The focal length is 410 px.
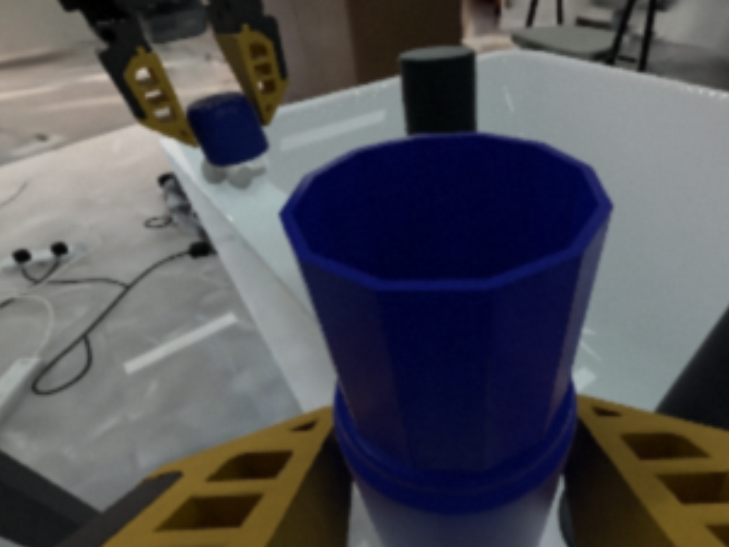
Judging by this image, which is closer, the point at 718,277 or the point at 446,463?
the point at 446,463

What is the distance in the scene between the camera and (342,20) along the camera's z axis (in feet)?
4.510

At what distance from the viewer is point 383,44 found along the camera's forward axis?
143.7 cm

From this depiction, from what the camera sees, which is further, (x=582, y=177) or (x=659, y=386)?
(x=659, y=386)

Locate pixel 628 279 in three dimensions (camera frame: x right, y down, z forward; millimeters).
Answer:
(544, 11, 743)

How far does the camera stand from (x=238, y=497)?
0.061 meters

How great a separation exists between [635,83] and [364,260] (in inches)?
33.37

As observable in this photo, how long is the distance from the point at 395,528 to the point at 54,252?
1704 millimetres

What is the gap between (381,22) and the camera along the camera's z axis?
55.09 inches

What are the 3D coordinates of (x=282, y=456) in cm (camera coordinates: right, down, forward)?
(-1.3, 3.2, 7.3)

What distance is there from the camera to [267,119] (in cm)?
31.5

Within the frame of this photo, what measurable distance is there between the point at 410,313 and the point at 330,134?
2.388 feet

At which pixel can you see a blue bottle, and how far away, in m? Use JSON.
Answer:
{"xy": [475, 340], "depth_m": 0.037}

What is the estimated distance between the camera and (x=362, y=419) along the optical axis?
0.057 m

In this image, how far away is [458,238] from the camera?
7.2 centimetres

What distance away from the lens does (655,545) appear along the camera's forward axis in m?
0.040

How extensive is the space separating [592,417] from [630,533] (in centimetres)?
2.4

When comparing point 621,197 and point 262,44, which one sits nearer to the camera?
point 262,44
